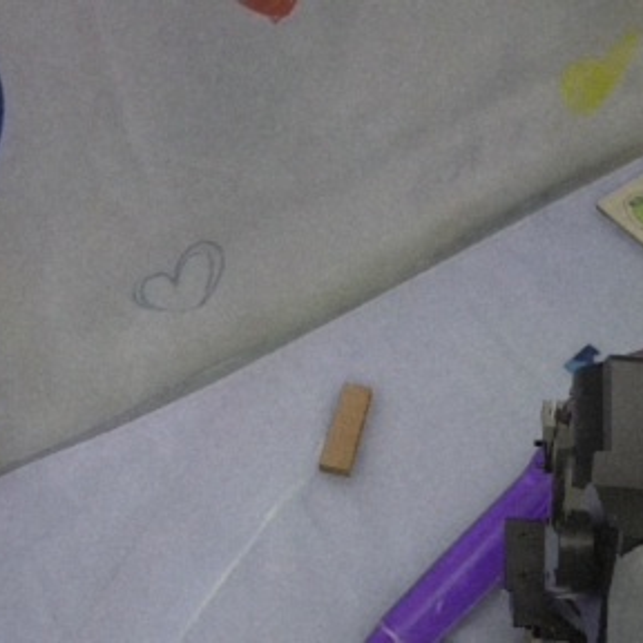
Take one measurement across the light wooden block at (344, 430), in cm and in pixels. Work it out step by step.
Physical span ~ 7.8 cm
Edges: (332, 475), (357, 384)
Apparent span = sqrt((357 - 332)**2 + (475 - 384)**2) = 94 px
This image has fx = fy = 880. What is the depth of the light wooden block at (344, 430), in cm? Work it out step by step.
Distance = focal length * physical span / apparent span = 880 * 7.8 / 94 = 73.0 cm
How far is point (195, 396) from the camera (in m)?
0.75
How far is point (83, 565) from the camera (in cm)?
67.7
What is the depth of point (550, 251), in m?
0.77
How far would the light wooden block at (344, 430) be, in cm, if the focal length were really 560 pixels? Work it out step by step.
Distance = focal length * physical span / apparent span = 560 * 7.8 / 94 = 46.5 cm
